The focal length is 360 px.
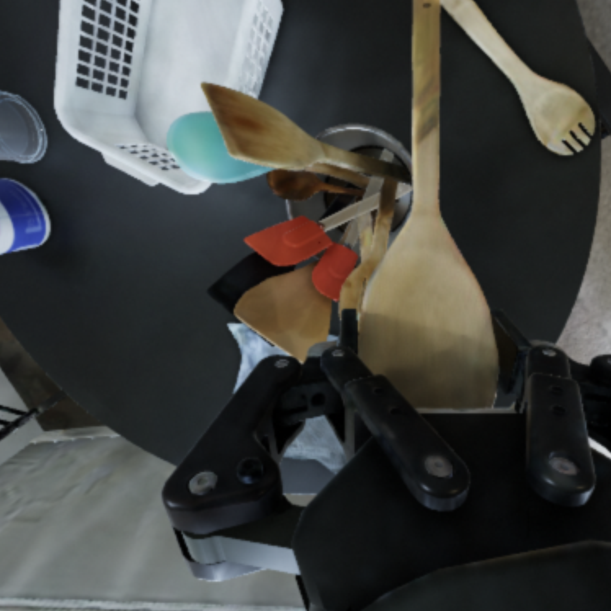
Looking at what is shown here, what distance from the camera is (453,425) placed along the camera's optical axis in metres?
0.086

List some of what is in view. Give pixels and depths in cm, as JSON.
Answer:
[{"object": "white basket", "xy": [213, 28], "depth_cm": 52.4}, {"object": "wooden spoon", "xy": [405, 324], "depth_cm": 15.6}, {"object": "wooden spatula", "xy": [286, 298], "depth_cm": 36.6}, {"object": "wooden fork", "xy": [548, 124], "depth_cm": 43.9}, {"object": "white lidded wipes canister", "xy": [12, 211], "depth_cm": 63.7}]

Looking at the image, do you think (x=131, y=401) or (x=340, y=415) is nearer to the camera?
(x=340, y=415)

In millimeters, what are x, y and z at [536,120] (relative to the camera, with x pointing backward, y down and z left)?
(-440, -225, -292)

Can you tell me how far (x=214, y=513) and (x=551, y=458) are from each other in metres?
0.070

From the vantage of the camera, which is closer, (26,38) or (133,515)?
(26,38)

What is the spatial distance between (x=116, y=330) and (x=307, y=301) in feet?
1.686

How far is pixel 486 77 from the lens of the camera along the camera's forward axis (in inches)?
17.76

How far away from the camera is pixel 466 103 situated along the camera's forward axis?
0.465m

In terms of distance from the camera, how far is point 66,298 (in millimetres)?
747

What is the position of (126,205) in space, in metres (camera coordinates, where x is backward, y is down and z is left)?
(-0.647, -0.150, 0.272)

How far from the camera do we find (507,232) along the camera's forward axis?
1.622 ft

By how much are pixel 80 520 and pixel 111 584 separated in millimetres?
392

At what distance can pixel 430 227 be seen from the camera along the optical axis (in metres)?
0.175

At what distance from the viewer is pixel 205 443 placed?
0.282ft

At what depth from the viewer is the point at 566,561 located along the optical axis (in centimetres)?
3.2

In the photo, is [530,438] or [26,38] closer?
[530,438]

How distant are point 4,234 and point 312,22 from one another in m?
0.534
